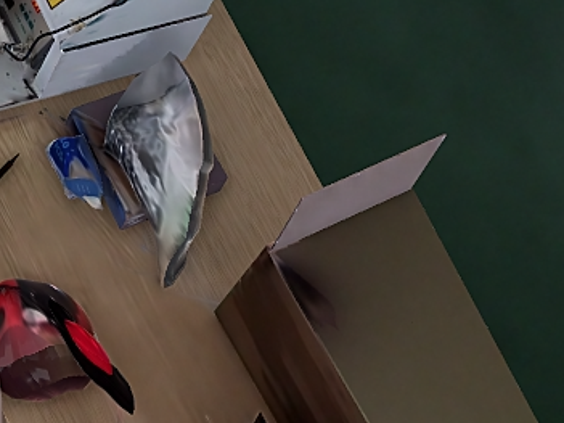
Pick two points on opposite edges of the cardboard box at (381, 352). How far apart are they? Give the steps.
Physical size ≈ 31.1 cm
Edges: (266, 403), (477, 310)
Size in pixels = √((477 − 266)² + (403 − 310)²) = 231 px
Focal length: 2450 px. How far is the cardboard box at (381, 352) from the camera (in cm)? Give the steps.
Depth = focal length × physical size ÷ size in pixels = 2450 × 31.1 ÷ 231 = 329.8 cm
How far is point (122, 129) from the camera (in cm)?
339.2
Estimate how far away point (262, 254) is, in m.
3.238
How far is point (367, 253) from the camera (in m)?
3.263
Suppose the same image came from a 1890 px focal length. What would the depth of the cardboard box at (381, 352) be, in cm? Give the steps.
Depth = focal length × physical size ÷ size in pixels = 1890 × 31.1 ÷ 231 = 254.5 cm
